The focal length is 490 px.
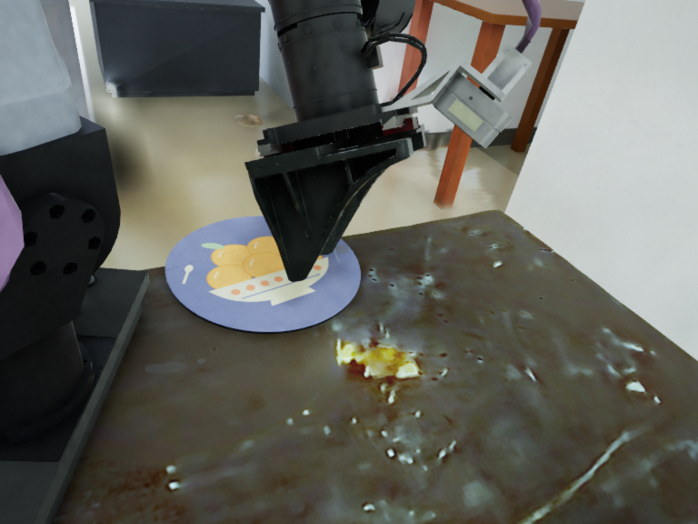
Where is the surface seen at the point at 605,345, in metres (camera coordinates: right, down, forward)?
(0.206, 0.067, 0.392)

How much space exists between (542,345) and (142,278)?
0.300 meters

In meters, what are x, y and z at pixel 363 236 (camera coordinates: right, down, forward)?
(0.014, -0.025, 0.469)

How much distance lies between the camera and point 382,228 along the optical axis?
6.103 ft

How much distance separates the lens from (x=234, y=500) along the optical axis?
25.2 cm

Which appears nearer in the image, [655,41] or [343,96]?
[343,96]

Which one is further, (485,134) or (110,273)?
(110,273)

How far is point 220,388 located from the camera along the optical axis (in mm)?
306

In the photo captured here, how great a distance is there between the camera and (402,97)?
0.283 m

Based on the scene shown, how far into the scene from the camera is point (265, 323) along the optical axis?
0.353 meters

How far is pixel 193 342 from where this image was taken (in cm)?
33.3

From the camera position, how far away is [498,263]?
46.4cm

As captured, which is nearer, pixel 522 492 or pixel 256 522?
pixel 256 522

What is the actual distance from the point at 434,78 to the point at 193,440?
0.245 m

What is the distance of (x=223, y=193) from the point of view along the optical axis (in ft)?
6.260

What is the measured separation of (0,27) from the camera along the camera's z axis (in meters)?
0.158

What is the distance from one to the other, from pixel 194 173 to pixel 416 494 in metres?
1.925

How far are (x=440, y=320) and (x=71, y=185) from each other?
0.907 feet

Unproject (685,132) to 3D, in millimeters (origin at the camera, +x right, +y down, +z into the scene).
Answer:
(669, -257, 974)

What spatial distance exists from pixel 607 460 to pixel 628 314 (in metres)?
0.170

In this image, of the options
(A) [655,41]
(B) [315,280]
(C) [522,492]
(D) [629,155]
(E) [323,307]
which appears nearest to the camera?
(C) [522,492]

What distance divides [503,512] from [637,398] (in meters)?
0.152

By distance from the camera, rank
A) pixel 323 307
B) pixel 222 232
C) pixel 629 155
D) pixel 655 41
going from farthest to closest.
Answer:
pixel 629 155, pixel 655 41, pixel 222 232, pixel 323 307
